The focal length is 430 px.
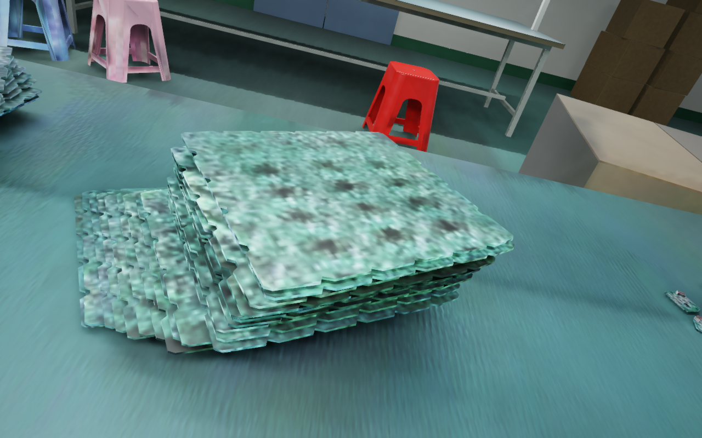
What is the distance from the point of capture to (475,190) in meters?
0.565

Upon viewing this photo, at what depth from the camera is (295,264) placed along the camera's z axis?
0.644ft

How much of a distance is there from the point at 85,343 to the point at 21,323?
0.132 feet

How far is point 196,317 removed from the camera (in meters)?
0.238

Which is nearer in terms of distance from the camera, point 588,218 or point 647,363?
point 647,363

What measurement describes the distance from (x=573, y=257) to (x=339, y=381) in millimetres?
329

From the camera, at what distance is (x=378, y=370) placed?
0.936ft

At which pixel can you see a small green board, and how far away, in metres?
[683, 304], 0.440 metres

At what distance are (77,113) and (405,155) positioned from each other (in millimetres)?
390

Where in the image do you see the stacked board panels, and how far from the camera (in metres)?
[368,185], 0.278 metres

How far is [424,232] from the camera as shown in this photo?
0.806 feet

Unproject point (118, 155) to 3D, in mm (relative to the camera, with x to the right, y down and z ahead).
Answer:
(-233, -64, 435)

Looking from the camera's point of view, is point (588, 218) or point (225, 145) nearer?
point (225, 145)

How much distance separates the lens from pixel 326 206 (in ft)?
0.804

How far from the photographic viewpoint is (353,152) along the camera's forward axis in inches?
12.49

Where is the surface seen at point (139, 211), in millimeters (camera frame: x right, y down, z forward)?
(-156, -6, 318)

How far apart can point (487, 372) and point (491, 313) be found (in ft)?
0.218

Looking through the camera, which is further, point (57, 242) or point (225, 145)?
point (57, 242)

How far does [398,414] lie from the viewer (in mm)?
262
